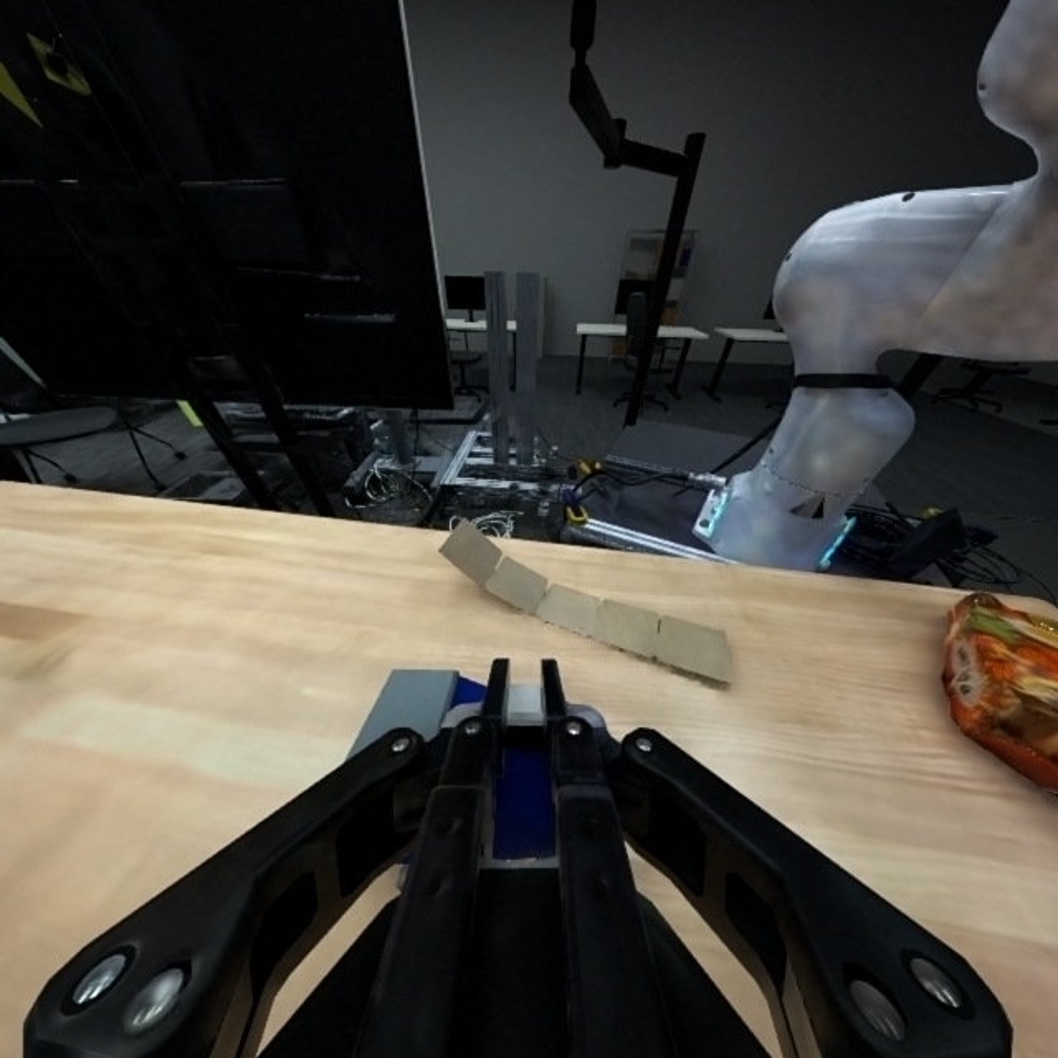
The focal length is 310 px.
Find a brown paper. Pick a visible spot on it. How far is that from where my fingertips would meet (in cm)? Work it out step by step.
Where the fingertips would meet: pixel (525, 681), depth ≈ 13.4 cm
Brown paper: pixel (630, 630), depth ≈ 25.5 cm
Forward = object depth - fingertip depth = 25.5 - 13.4 = 12.1 cm
Right of the fingertips ≈ 8.6 cm
Down from the fingertips ≈ 1.9 cm
Straight-line distance = √(forward² + right² + down²) = √(12.1² + 8.6² + 1.9²) = 15.0 cm
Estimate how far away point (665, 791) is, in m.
0.073
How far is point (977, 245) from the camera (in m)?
0.228
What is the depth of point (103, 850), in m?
0.156
